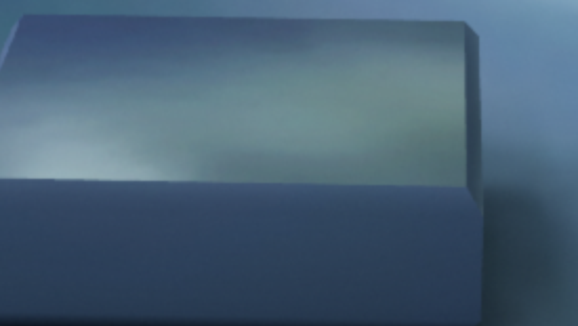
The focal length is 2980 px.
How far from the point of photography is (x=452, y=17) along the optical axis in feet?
2.156

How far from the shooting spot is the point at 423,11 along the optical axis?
0.661 meters

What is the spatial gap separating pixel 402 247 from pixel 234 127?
41mm

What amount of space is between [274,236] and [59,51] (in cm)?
7.8

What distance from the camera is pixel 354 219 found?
0.480 m

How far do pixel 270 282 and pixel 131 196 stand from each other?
27mm

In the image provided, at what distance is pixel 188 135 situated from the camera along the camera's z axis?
501 mm

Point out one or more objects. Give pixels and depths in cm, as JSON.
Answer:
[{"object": "dark blue box", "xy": [200, 112], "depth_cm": 51.1}]

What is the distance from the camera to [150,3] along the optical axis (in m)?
0.667

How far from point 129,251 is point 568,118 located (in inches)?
5.64

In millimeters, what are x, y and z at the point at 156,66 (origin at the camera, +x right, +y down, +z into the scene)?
(-24, -17, 533)

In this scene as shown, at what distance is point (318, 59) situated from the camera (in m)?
0.536

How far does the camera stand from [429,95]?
51.9cm

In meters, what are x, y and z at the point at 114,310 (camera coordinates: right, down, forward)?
(-0.029, 0.024, 0.488)

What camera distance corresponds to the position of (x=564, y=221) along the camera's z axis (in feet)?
1.801
